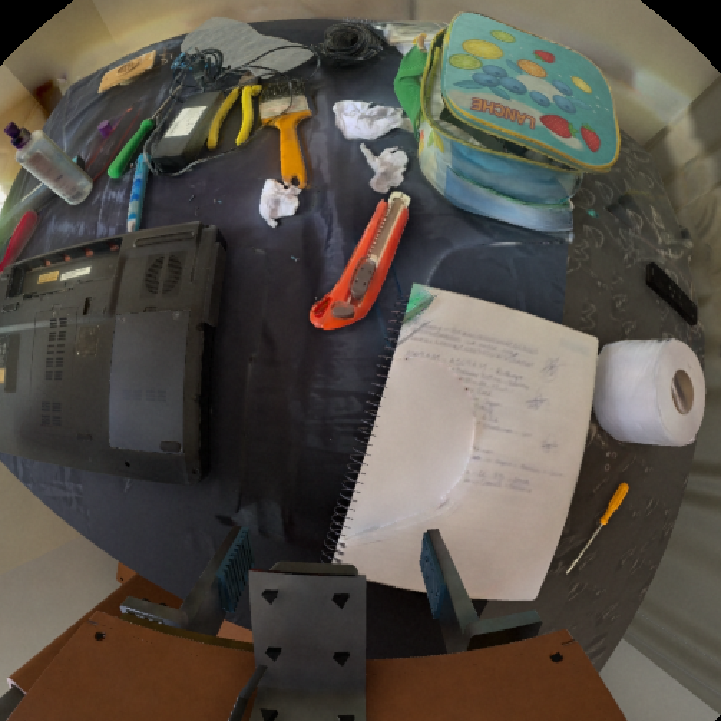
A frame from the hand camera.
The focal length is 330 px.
(1) Judging from the image, how far is the colourful lunch bag seen at [472, 58] from the black laptop seen at [35, 349], in centimetres? Round it. Reply in plain English.
Solution: 56 centimeters
(2) Please report the distance between the lens and the white toilet paper roll seen at [668, 409]. In centimetres, please. Round it. Reply in plain English.
Solution: Roughly 22 centimeters.
(3) So how far away from us is the black laptop seen at [35, 349] in this picture, in centimetres? Round it. Reply in plain English.
Solution: Around 25 centimeters.
(4) What's the depth to the colourful lunch bag seen at [472, 58], in centimetres? Round it. Reply in plain English.
Solution: Approximately 23 centimeters.
